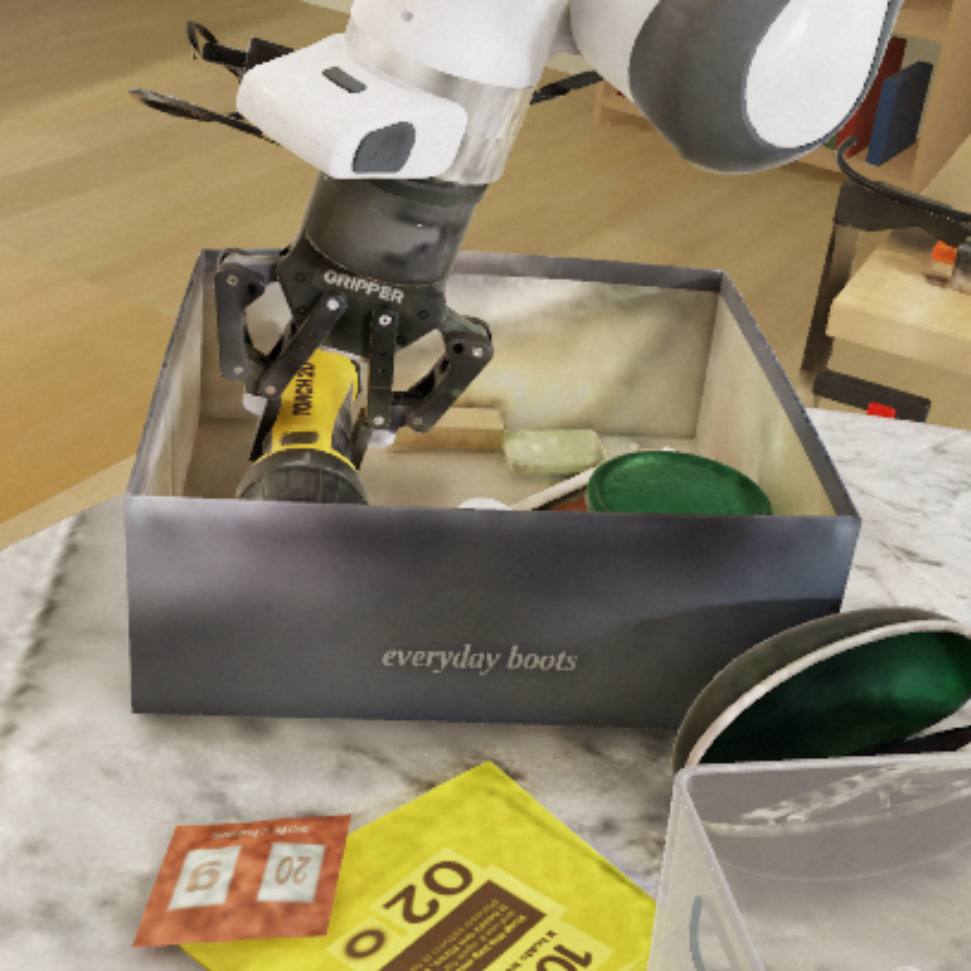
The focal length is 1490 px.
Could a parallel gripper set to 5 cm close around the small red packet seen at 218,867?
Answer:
No
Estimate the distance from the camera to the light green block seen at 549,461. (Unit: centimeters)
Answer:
85.7 cm
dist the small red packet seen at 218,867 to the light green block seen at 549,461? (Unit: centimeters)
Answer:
35.1 cm
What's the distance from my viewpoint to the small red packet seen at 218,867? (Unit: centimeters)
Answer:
57.7 cm
